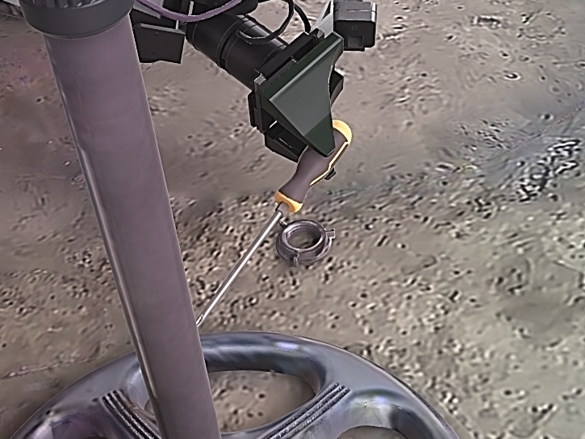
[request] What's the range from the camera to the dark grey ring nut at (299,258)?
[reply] ~100.0 cm
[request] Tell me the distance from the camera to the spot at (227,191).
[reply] ~108.1 cm
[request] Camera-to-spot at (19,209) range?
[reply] ~108.2 cm
